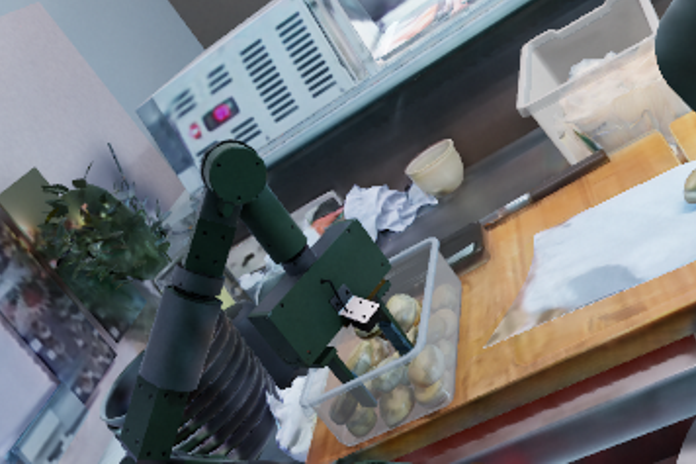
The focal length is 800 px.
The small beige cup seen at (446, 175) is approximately 0.1 m in width.
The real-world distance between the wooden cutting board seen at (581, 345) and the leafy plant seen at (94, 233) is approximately 0.9 m.
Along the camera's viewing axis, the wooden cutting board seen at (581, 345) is 0.8 m out.
